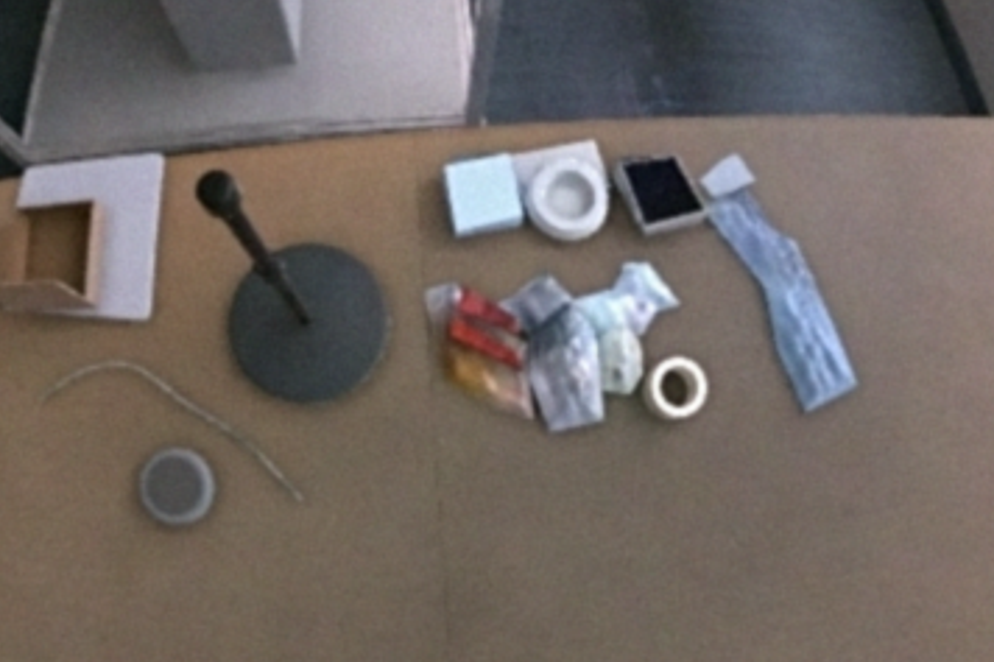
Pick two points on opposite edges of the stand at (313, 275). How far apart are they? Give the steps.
True span: about 16.9 cm
Edges: (234, 293), (362, 264)
Span in pixels = sqrt((362 - 234)^2 + (293 - 264)^2) = 131 px
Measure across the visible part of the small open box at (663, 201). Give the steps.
True span: about 10.9 cm
Edges: (641, 156), (677, 228)
Span in pixels = sqrt((677 - 641)^2 + (228 - 156)^2) = 80 px
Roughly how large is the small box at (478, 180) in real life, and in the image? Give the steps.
True span: about 10.9 cm
Edges: (473, 153), (489, 231)
Span in pixels = sqrt((489 - 473)^2 + (231 - 153)^2) = 80 px
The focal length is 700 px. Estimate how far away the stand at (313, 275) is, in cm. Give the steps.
Depth = focal length * true span / span in pixels = 700 * 16.9 / 131 = 90.3 cm
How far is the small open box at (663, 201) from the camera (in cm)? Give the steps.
Depth = focal length * true span / span in pixels = 700 * 10.9 / 80 = 95.4 cm
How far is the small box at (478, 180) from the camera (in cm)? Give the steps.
Depth = focal length * true span / span in pixels = 700 * 10.9 / 80 = 95.4 cm
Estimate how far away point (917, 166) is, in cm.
96.7
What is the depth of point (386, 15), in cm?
173.7
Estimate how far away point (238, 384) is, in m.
0.86
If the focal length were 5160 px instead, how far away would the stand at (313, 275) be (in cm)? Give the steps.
Depth = focal length * true span / span in pixels = 5160 * 16.9 / 131 = 665.7 cm
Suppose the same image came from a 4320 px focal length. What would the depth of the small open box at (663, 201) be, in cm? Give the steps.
Depth = focal length * true span / span in pixels = 4320 * 10.9 / 80 = 588.6 cm
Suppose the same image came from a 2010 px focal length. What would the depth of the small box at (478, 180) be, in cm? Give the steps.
Depth = focal length * true span / span in pixels = 2010 * 10.9 / 80 = 273.9 cm
